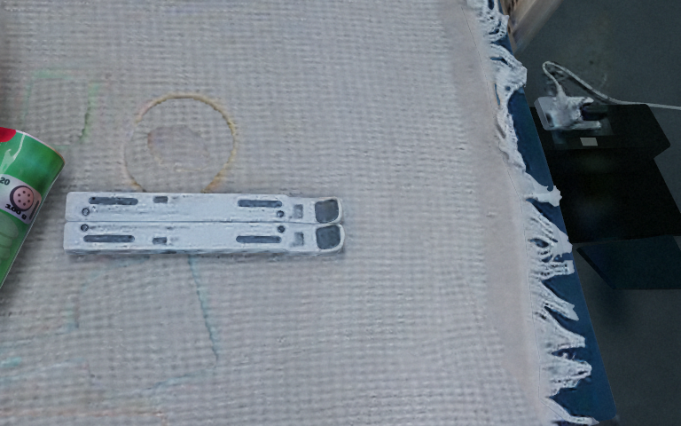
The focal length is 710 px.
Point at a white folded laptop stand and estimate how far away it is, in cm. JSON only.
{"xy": [136, 228], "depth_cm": 71.0}
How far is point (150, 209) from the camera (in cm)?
72.1
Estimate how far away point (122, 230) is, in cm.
70.7
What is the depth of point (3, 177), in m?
0.646
